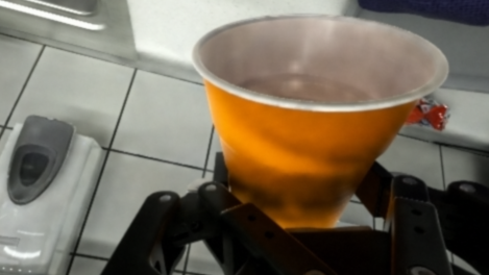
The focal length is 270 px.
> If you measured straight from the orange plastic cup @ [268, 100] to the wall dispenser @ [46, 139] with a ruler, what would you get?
Around 0.467 metres.
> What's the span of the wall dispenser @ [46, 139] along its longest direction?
Around 0.144 metres.
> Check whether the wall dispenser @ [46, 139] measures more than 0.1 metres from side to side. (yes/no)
No.
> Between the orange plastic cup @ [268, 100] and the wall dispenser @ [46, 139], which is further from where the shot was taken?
The wall dispenser.
